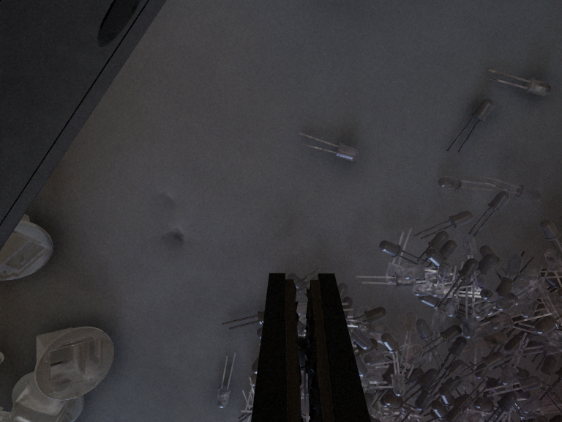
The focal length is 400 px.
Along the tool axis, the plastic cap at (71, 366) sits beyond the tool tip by 0.031 m.
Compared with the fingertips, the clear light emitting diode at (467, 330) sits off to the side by 0.072 m to the right.
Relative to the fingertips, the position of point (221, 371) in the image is lower.
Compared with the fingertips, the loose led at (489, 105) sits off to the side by 0.076 m to the right.
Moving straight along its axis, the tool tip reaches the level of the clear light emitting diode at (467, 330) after 0.036 m.
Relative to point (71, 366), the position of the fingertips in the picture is higher.
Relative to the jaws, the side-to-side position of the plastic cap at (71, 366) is 0.095 m to the left.
